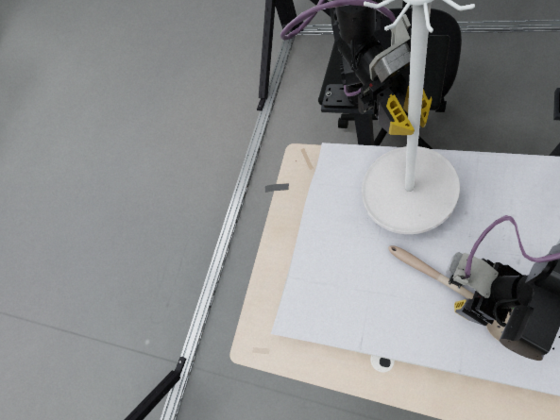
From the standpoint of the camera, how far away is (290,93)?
6.346 feet

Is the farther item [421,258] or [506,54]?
[506,54]

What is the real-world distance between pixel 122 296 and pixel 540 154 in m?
2.146

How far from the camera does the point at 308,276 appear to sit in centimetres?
72.1

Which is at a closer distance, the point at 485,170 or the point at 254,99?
the point at 485,170

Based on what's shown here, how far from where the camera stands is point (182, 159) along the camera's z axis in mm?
1969

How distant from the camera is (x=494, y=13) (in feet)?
5.676

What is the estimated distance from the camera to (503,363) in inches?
20.16

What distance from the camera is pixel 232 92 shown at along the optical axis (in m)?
2.086

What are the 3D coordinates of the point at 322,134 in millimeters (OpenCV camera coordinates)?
(252, -384, 1737)

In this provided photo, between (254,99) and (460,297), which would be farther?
(254,99)

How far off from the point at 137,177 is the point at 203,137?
18.08 inches

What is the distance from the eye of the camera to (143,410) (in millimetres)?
1196

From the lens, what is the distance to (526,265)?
57.0 centimetres

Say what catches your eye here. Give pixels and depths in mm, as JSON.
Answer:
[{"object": "slotted skimmer spoon", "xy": [414, 260], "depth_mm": 636}, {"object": "white utensil stand", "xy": [426, 179], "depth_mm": 661}]

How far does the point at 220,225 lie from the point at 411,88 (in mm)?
1370

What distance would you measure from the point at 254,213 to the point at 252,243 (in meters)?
0.161

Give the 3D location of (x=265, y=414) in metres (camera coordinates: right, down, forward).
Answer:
(-0.052, 0.864, 1.202)
